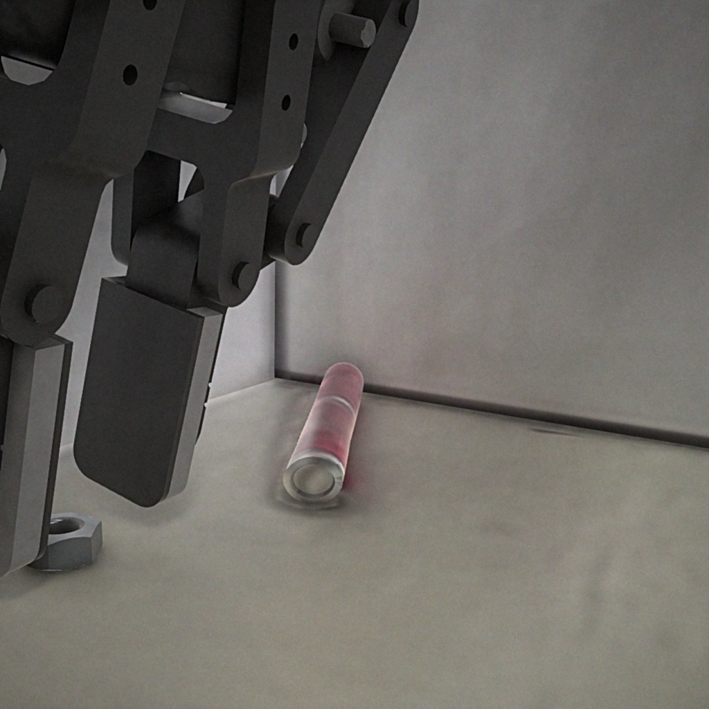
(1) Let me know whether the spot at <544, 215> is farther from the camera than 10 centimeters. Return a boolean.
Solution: True
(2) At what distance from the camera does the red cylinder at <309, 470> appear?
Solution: 17.2 centimeters
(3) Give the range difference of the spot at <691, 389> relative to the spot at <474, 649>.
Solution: 9.4 centimeters
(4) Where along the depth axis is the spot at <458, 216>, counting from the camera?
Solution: 24.2 centimeters
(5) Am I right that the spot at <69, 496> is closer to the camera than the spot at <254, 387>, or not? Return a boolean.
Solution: True
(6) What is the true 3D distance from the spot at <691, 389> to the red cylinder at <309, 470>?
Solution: 10.3 centimeters
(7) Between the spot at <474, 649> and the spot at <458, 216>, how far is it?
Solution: 14.6 centimeters
